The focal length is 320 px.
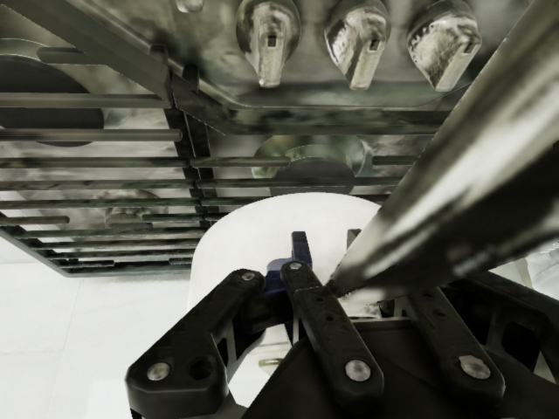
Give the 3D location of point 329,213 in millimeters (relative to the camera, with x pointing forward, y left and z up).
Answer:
(211, -33, -3)

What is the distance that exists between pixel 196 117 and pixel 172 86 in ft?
0.098

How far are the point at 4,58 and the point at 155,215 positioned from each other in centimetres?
19.9

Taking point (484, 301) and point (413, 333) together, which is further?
point (484, 301)

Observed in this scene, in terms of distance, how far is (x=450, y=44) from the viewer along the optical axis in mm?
210

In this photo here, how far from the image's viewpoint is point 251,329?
0.121 meters

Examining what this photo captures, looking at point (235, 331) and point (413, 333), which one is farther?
point (235, 331)

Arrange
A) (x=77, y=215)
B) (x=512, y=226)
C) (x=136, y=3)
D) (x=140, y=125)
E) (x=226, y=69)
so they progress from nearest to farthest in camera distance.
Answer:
(x=512, y=226) → (x=136, y=3) → (x=226, y=69) → (x=140, y=125) → (x=77, y=215)

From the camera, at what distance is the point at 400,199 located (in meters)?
0.045

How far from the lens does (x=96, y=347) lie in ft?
1.713

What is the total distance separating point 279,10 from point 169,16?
0.078 m

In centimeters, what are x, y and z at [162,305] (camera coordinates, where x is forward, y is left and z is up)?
(56.2, 20.4, -16.9)

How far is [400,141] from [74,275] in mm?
531

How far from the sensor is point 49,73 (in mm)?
234

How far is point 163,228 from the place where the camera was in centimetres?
41.3

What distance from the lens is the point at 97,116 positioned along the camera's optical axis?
27.1 centimetres

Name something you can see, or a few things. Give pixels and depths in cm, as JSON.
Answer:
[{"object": "hob grate", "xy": [267, 120], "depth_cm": 25.9}, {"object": "hob knob", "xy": [262, 31], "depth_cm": 18.7}]

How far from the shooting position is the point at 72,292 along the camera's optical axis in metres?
0.563
